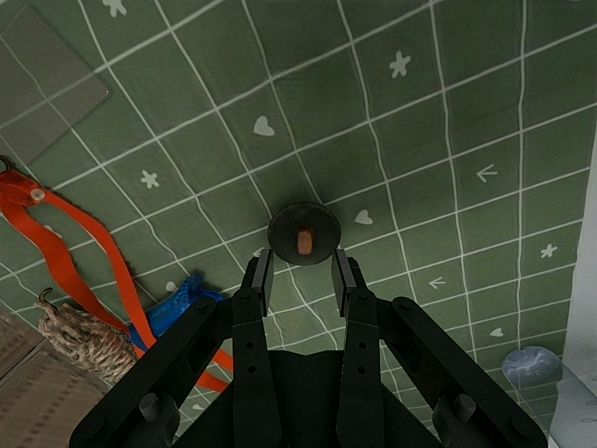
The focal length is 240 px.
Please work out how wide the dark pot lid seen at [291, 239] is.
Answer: Around 5.8 cm, I'd say.
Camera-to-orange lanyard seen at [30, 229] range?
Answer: It's roughly 19.7 cm from the lens.
